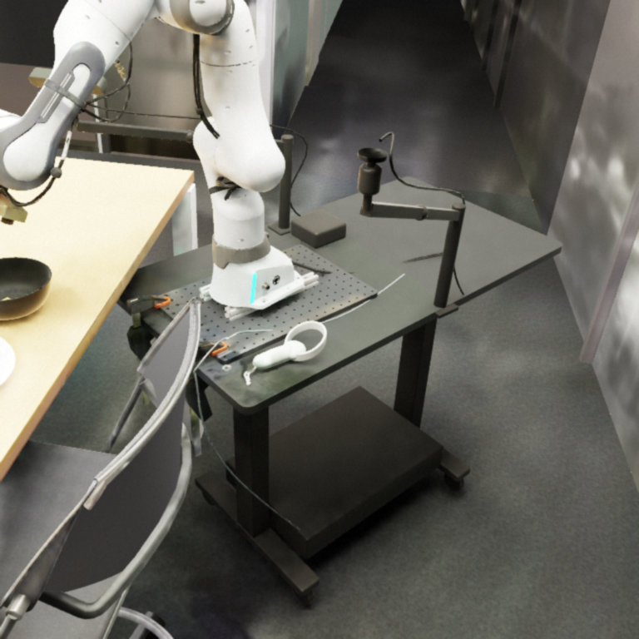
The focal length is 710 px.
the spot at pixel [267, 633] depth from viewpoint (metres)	1.97
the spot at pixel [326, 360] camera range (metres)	1.52
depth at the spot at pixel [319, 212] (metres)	2.00
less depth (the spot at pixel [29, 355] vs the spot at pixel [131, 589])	spot at pixel [29, 355]
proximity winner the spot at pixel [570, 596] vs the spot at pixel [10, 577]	spot at pixel [10, 577]
